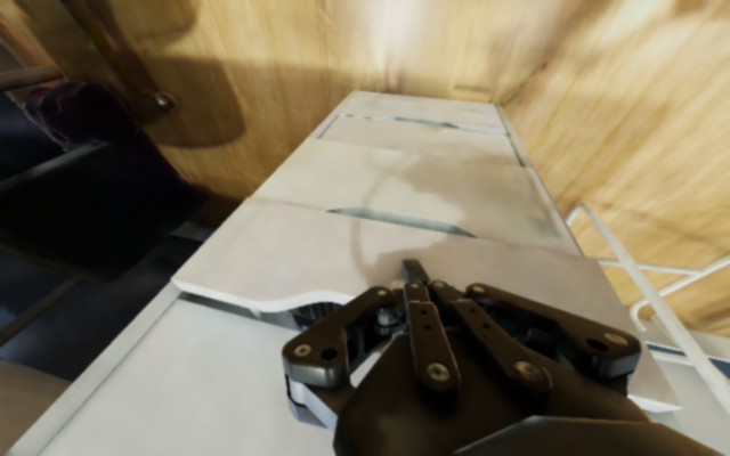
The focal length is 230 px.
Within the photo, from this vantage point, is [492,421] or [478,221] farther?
[478,221]

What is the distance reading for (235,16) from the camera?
54.0cm

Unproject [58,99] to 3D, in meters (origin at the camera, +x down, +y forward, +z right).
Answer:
(-0.382, 0.676, -0.911)

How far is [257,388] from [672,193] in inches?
38.94

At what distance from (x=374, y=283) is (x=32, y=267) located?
1448 millimetres

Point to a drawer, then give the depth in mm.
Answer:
(467, 121), 451 mm

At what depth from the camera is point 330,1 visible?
483mm

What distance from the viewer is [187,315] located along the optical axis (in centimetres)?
17.1

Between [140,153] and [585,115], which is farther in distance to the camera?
[140,153]

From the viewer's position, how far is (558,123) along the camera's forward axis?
54.0cm

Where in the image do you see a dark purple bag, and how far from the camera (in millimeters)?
(99,122), 719 millimeters

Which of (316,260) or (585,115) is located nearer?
(316,260)

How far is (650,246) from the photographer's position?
2.322 feet

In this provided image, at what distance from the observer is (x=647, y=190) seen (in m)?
0.598

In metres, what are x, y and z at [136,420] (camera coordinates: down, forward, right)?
(0.109, 0.128, -0.129)

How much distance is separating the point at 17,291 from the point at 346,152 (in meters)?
1.394

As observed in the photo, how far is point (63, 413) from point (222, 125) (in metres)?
0.835

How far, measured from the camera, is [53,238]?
653 mm

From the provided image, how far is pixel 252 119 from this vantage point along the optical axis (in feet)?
2.361
